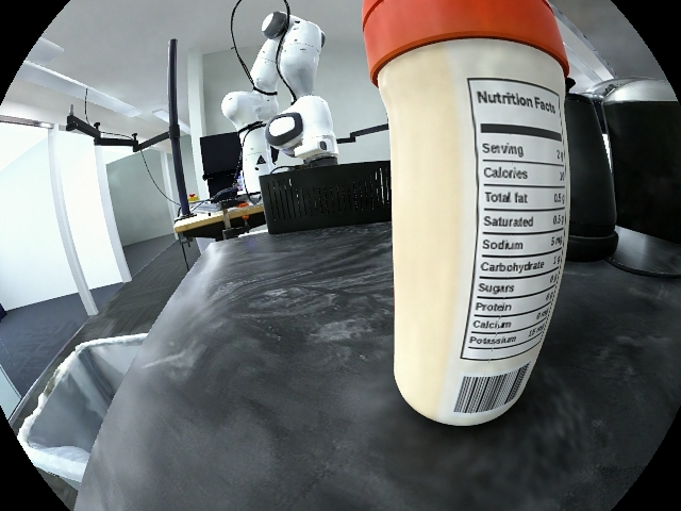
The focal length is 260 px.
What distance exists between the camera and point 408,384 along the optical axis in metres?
0.095

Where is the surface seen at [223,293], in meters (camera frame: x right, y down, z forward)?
(-0.119, 0.039, 0.242)

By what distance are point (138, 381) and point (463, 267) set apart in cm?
19.3

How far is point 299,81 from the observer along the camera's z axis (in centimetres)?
59.9

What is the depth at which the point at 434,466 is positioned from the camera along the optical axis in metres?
0.070

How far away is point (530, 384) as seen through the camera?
94 millimetres

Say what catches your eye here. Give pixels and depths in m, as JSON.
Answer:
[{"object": "kettle base cord", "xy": [629, 270], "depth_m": 0.151}, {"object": "black cutlery box", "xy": [319, 215], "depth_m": 0.453}, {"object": "creamer bottle", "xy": [450, 316], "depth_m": 0.069}]

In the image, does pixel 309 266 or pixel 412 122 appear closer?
pixel 412 122

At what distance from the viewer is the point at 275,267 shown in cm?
29.8

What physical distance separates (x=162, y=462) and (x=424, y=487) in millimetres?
113

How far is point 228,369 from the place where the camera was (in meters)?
0.136

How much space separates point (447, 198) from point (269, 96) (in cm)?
96.8

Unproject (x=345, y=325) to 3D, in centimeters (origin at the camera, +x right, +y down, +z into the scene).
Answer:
(0.3, 4.9, 17.4)

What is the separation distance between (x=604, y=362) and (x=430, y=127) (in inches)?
6.52

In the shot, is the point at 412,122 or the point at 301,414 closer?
the point at 412,122

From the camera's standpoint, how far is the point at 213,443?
3.36 inches

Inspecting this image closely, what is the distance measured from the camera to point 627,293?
0.416 ft

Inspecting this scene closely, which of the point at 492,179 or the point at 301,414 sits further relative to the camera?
the point at 301,414
